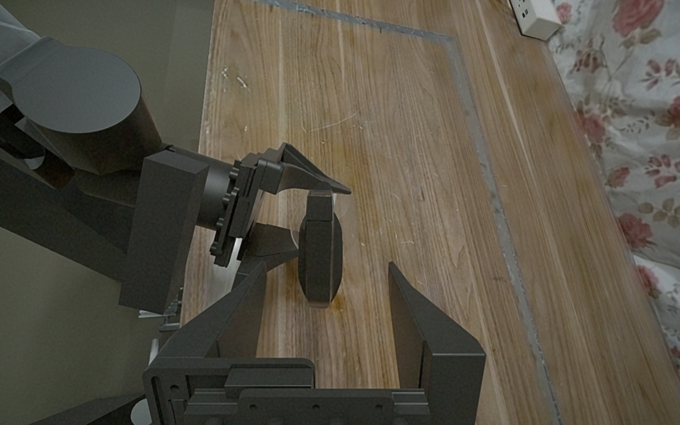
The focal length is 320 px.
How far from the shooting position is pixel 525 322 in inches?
18.53

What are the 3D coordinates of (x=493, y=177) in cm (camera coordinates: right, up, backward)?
(26.7, 6.1, -55.9)

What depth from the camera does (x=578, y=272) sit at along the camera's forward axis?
20.95 inches

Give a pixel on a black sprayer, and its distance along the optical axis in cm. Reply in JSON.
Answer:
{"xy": [315, 272], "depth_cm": 19.9}

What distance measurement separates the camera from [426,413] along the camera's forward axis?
104 millimetres

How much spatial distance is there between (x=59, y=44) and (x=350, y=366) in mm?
385

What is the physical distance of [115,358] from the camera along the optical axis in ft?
3.367

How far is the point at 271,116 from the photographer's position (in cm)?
48.3

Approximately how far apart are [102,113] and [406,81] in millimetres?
520

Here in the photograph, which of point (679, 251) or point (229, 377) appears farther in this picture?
point (679, 251)

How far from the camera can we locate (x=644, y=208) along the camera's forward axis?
1.830 feet

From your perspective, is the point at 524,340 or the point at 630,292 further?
the point at 630,292

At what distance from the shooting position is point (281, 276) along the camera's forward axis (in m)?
0.402

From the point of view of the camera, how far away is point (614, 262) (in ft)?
1.845

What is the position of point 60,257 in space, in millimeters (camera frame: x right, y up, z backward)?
(-946, -152, -1085)

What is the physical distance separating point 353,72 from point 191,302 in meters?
0.442

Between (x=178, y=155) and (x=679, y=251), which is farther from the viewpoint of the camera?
(x=679, y=251)

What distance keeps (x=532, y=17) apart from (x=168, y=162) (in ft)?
2.813
